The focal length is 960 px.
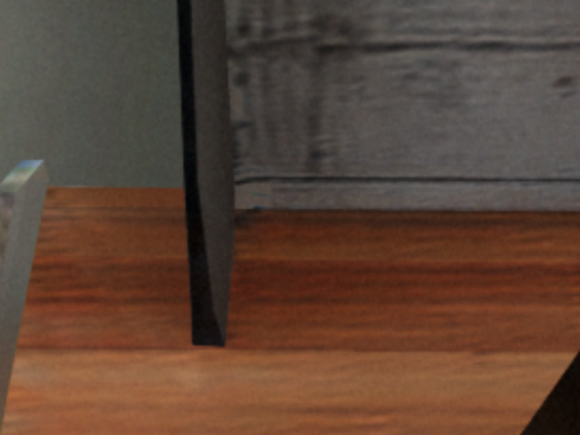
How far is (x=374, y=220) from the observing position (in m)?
0.291

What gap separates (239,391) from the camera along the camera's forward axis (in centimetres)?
25.6

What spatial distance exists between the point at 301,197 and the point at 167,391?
0.072 metres

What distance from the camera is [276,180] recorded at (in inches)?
11.08

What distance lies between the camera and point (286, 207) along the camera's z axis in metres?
0.292

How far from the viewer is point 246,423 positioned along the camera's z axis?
0.823ft

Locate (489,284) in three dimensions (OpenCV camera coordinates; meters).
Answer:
(0.058, 0.020, 0.278)

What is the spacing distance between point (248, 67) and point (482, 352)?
101 mm

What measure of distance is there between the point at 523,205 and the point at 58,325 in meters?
0.142

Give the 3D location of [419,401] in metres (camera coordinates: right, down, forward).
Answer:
(0.035, 0.050, 0.255)

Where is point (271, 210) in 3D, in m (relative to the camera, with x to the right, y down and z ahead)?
(-0.005, -0.002, 0.293)

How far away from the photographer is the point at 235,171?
0.278 meters

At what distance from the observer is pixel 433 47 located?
24.0cm

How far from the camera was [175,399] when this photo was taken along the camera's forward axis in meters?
0.255

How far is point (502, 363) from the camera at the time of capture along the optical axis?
0.263m

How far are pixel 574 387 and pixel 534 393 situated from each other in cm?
22.0

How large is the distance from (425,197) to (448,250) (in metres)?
0.018
